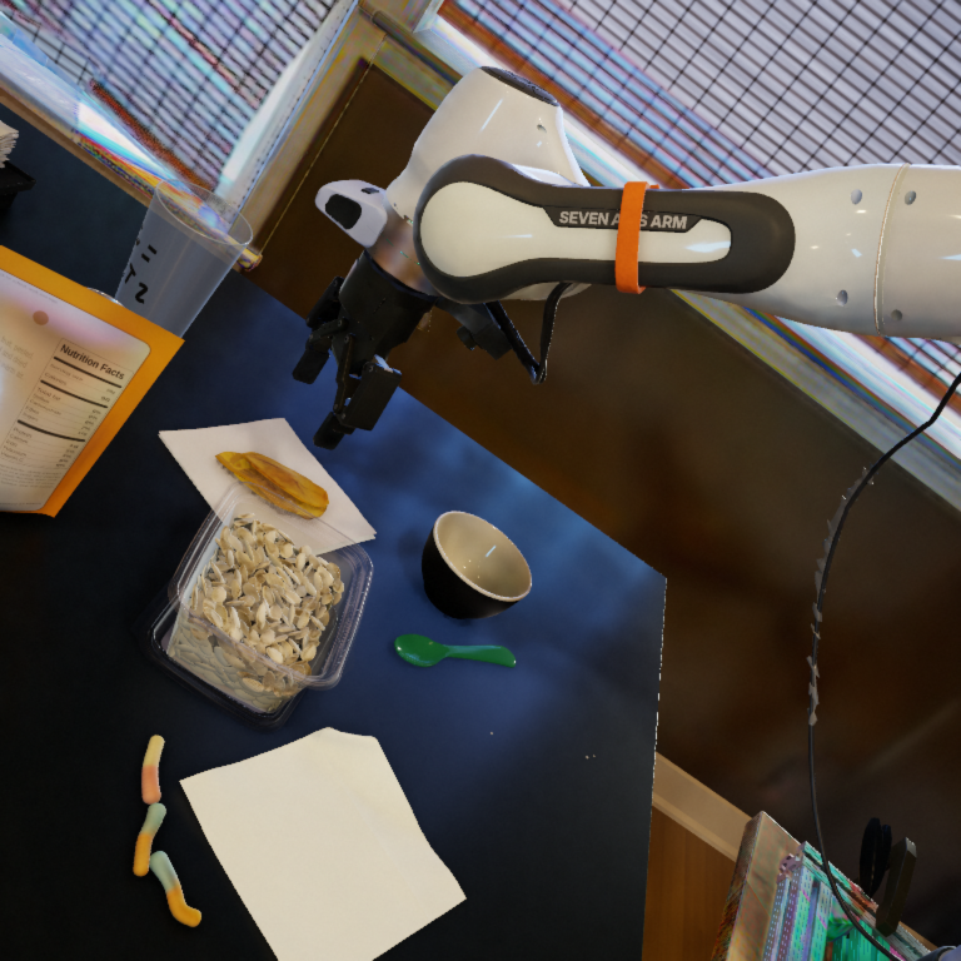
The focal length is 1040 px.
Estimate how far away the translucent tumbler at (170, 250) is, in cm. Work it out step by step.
Actual span: about 8.1 cm
Opposite edges: (139, 233), (222, 279)
Apparent span = sqrt((222 - 139)^2 + (279 - 233)^2) = 95 px
Distance from the camera = focal length * actual span / apparent span = 1040 * 8.1 / 95 = 88.7 cm
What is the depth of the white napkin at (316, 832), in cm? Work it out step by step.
Actual span: about 16.2 cm
Opposite edges: (270, 751), (384, 952)
Apparent span = sqrt((384 - 270)^2 + (952 - 751)^2) = 231 px
Distance from the camera = focal length * actual span / apparent span = 1040 * 16.2 / 231 = 72.9 cm
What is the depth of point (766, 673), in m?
2.10
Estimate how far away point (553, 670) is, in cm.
106.1
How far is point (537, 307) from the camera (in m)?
1.85
